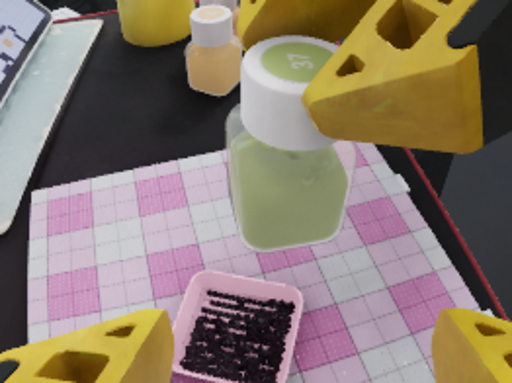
Query: If the end effector travels 0.06 meters straight along where it's pointed, does it stop short of the pink square bead tray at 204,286?
Result: yes
Query: Compute the lateral displacement of the pink square bead tray from the center of the fingertips.
Result: For the fingers to line up with the pink square bead tray, the hand should shift 0.04 meters to the left.
Query: Determine whether the yellow tape roll is positioned to the right of the gripper in the frame.
Result: no
Query: does the small jar at 262,178 fall within 0.08 meters of gripper tips
Result: yes
